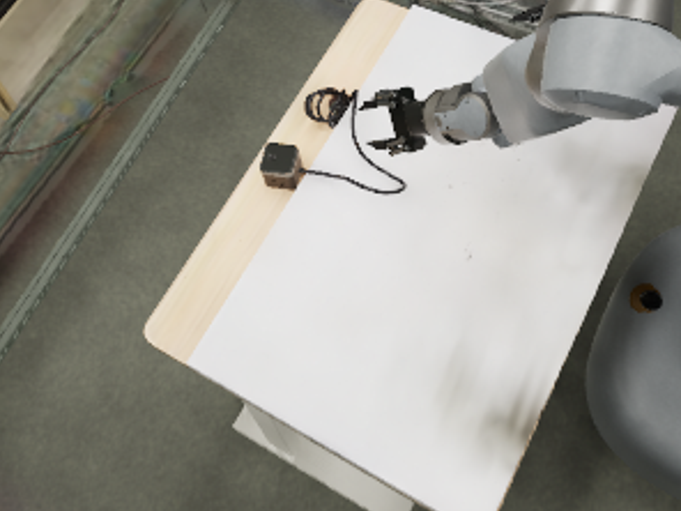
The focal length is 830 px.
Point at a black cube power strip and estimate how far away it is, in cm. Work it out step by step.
Location: (286, 159)
Endpoints: (282, 143), (282, 188)
Size in pixels = 188 − 143 = 45 px
Physical size ≈ 7.8 cm
Distance from the camera = focal length × physical size ÷ size in pixels = 830 × 7.8 ÷ 45 = 143.9 cm
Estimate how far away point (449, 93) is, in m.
1.048
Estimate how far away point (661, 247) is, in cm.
170.1
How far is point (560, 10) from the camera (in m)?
0.634
